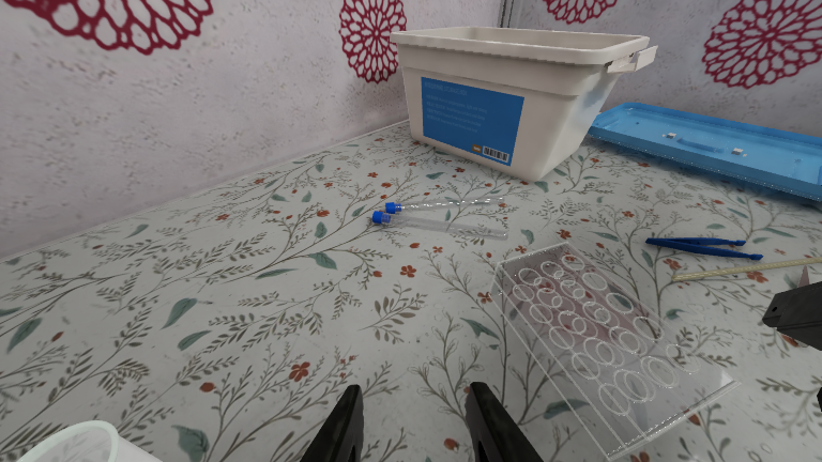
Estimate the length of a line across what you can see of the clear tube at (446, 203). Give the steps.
True size: about 14.6 cm
Opposite edges: (395, 207), (505, 199)
Size in the image = sqrt((505 - 395)^2 + (207 - 199)^2) = 110 px
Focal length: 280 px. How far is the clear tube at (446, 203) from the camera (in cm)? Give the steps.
Depth = focal length * true size / size in the image = 280 * 14.6 / 110 = 37.2 cm
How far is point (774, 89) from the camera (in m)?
0.532
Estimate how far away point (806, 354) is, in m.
0.215
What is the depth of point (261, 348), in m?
0.219
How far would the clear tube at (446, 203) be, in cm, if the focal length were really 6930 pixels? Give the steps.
Depth = focal length * true size / size in the image = 6930 * 14.6 / 110 = 919.8 cm
